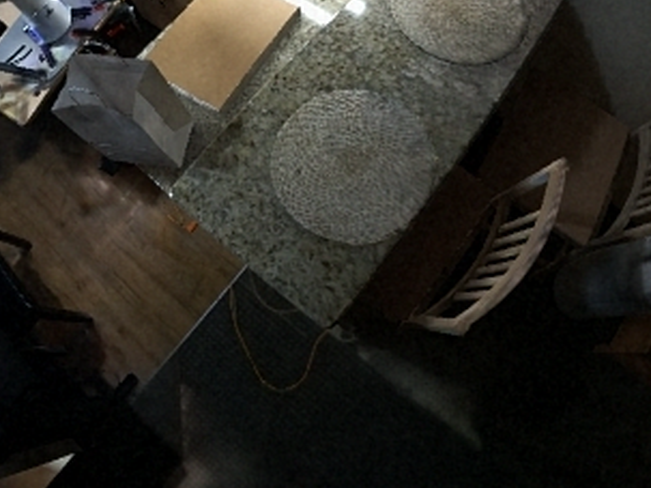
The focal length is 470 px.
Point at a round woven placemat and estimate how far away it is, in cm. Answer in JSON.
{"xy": [374, 162], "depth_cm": 107.4}
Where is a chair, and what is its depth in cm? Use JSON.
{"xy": [559, 115], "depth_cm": 139.1}
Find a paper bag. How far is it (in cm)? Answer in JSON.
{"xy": [127, 95], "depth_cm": 119.3}
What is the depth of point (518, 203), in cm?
133.2
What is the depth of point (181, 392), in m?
1.870
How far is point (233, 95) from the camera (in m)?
1.273
